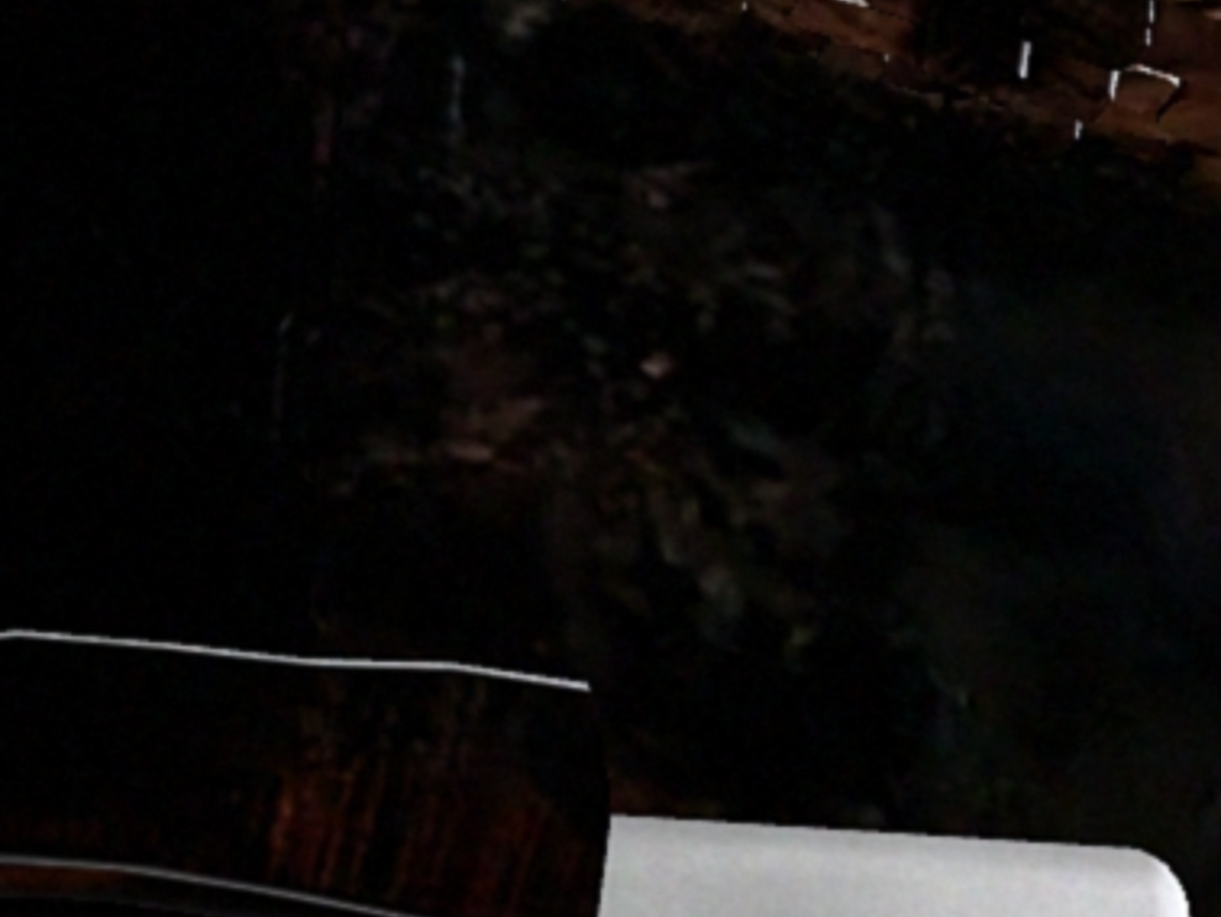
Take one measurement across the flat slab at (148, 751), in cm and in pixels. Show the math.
Physical size ≈ 6.9 cm
Edges: (133, 903), (160, 642)
Apparent size = √((160 − 133)² + (903 − 642)²) = 262 px
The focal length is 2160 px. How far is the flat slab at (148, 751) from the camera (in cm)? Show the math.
Distance = focal length × physical size ÷ apparent size = 2160 × 6.9 ÷ 262 = 56.9 cm
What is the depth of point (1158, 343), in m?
1.789
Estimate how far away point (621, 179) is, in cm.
171.3
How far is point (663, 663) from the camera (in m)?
1.529
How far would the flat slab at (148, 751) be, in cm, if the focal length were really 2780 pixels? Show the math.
Distance = focal length × physical size ÷ apparent size = 2780 × 6.9 ÷ 262 = 73.2 cm
